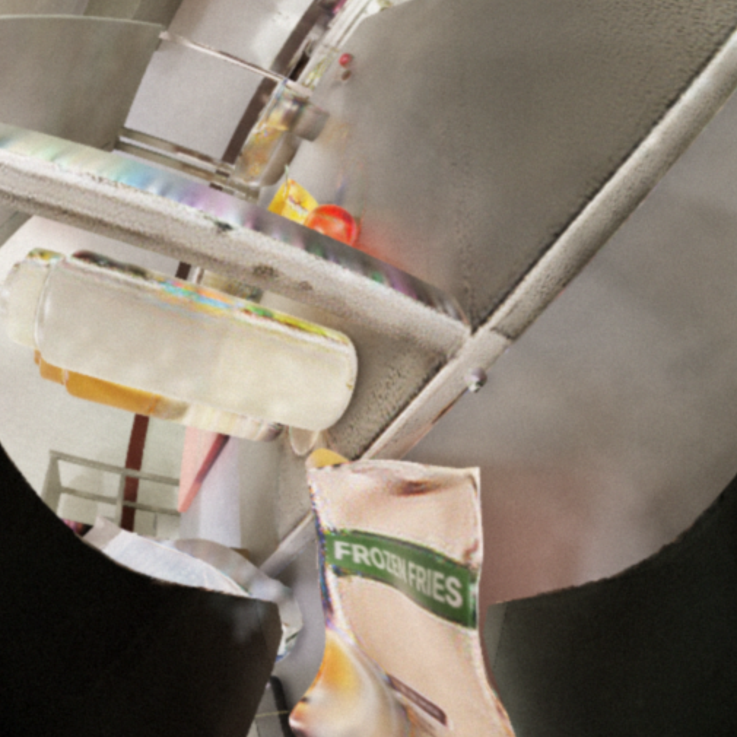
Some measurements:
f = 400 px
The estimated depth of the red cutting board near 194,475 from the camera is seventy-two centimetres.
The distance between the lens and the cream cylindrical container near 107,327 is eighteen centimetres.
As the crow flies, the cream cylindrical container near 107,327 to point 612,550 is twenty-five centimetres.
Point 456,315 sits eighteen centimetres from the camera.
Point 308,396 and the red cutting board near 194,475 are sixty centimetres apart.
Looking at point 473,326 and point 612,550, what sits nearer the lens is point 612,550.
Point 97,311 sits eighteen centimetres from the camera.
